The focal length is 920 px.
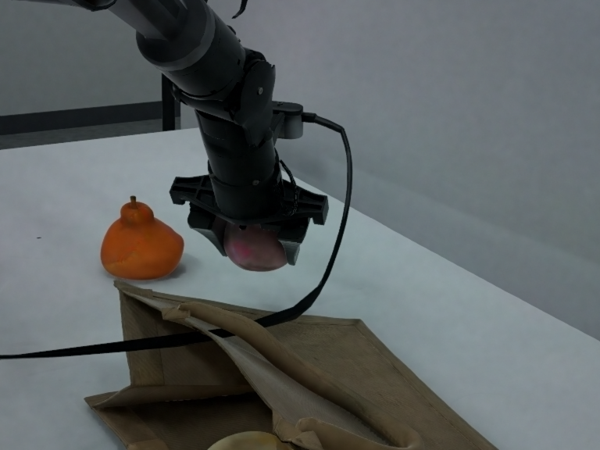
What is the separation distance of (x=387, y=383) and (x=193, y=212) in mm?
239

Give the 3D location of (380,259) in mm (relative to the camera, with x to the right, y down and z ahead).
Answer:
(94, 41, 1085)

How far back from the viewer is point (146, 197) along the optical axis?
1266mm

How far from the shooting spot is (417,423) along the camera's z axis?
28.70 inches

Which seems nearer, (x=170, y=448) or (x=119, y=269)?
(x=170, y=448)

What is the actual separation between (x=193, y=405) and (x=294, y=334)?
10.9 centimetres

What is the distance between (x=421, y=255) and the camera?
1102 millimetres

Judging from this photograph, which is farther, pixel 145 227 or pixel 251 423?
pixel 145 227

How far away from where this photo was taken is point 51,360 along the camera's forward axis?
83.2 centimetres

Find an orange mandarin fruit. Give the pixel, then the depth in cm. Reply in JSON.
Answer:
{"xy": [143, 255], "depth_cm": 98.8}

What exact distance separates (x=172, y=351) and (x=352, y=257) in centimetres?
41.0

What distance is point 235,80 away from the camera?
681 millimetres

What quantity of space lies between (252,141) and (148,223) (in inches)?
11.91

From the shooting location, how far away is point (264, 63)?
2.306 ft

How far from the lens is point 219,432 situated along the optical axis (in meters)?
0.72

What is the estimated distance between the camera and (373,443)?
559mm

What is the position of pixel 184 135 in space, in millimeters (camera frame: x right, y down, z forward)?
(-197, -153, 1578)

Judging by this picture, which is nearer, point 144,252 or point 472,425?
point 472,425
